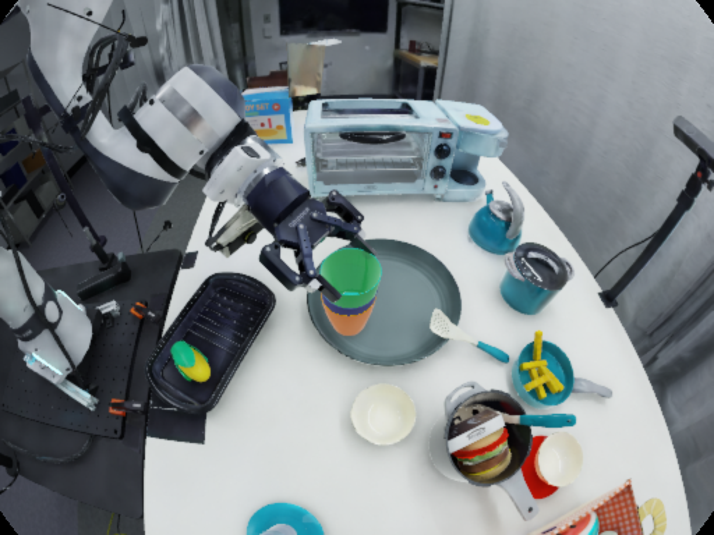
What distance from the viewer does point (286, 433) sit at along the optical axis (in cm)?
35.2

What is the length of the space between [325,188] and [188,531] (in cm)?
68.0

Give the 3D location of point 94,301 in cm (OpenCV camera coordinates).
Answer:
(-63.9, 8.3, 52.2)

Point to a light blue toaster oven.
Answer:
(373, 140)

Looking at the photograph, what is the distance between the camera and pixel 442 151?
0.574 meters

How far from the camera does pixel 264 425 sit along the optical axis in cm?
35.8

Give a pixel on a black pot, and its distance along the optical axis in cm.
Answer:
(515, 484), 24.3 cm

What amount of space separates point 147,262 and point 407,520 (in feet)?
2.468

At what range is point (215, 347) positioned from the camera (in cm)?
43.2

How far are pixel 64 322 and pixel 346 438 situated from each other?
1.733 ft

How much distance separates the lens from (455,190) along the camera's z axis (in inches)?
26.54

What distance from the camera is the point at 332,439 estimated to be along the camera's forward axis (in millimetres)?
350

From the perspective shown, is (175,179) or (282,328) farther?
(282,328)

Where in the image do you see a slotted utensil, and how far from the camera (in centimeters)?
[441,332], 41.4 centimeters

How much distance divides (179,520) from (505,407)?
46.5 cm

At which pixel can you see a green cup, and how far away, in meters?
(361,282), 0.431 meters

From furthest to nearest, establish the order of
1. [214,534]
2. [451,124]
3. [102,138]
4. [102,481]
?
1. [451,124]
2. [102,481]
3. [214,534]
4. [102,138]

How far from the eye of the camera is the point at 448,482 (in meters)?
0.306

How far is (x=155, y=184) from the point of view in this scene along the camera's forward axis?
0.819 ft

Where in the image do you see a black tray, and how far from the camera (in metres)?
[226,336], 0.444 metres

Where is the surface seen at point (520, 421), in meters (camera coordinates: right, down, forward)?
(0.196, 0.184, 0.285)

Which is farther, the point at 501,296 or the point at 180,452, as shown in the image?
the point at 501,296
